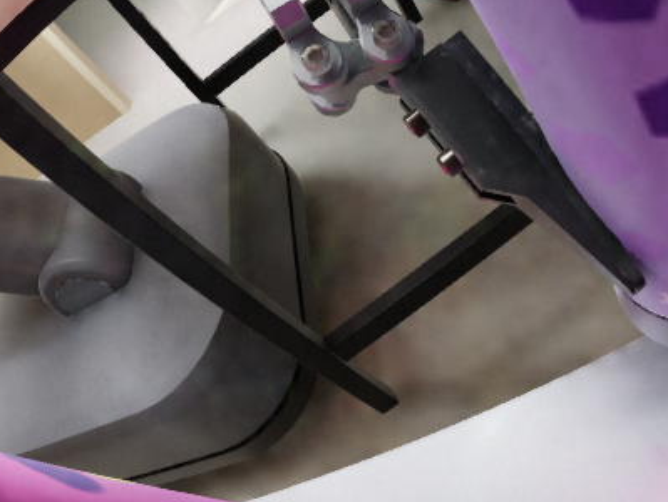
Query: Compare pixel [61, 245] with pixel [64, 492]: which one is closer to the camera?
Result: pixel [64, 492]
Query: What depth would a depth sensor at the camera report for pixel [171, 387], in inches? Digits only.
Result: 27.8
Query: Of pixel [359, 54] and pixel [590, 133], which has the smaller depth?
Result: pixel [590, 133]
